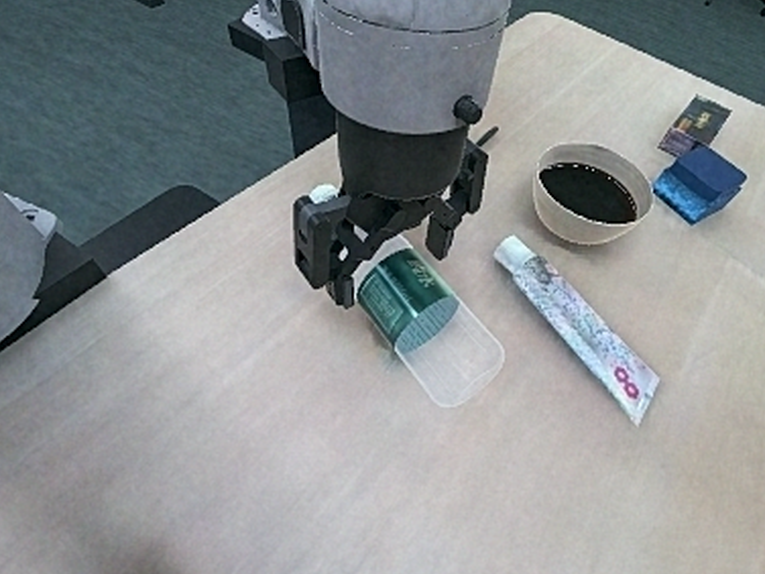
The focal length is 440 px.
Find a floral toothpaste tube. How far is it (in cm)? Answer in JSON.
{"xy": [540, 277], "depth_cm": 38.3}
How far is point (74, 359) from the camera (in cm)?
32.4
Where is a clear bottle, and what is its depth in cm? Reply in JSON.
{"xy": [405, 296], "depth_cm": 31.7}
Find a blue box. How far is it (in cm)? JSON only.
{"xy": [692, 196], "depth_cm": 47.7}
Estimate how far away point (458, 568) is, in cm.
27.9
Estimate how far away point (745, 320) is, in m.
0.423
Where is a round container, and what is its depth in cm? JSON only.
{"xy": [578, 184], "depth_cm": 45.6}
